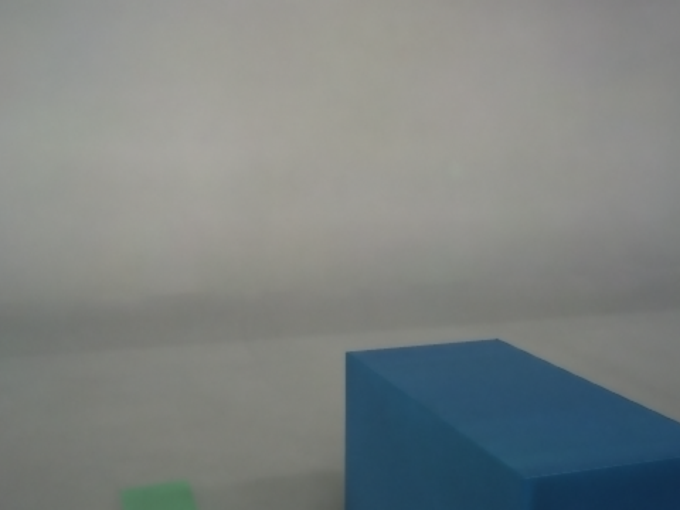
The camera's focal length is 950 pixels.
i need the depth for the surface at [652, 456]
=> About 16 cm
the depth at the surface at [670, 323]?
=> About 44 cm
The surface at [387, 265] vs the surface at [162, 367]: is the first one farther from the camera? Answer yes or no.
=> Yes
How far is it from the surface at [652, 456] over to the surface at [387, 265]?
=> About 29 cm
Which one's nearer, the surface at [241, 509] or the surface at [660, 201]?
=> The surface at [241, 509]
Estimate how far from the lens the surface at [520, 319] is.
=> About 44 cm
